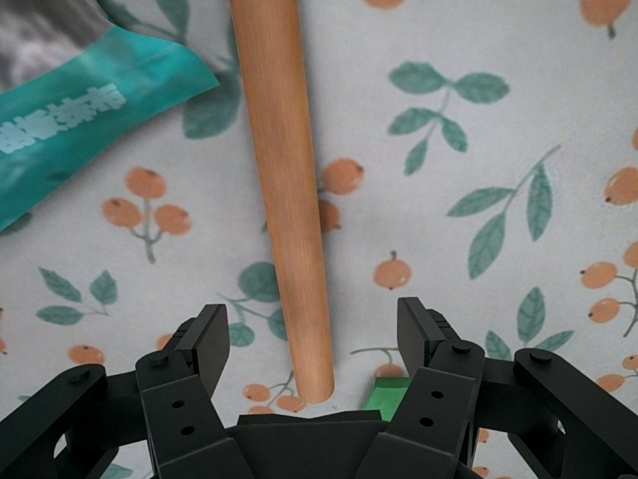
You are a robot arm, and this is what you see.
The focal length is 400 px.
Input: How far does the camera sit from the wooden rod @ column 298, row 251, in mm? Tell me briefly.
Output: Roughly 202 mm from the viewpoint.
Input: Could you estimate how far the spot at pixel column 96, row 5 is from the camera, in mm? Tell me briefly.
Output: Around 162 mm.
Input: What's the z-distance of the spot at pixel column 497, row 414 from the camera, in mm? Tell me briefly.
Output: Close to 103 mm.
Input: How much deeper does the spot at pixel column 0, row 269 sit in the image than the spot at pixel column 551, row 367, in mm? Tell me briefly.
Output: I'd say 134 mm.
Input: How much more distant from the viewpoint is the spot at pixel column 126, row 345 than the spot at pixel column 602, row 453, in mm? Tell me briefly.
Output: Around 191 mm, I think.
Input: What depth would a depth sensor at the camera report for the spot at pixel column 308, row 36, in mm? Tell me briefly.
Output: Somewhere near 176 mm.
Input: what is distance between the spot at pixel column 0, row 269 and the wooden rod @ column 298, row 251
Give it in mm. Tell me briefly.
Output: The distance is about 178 mm.
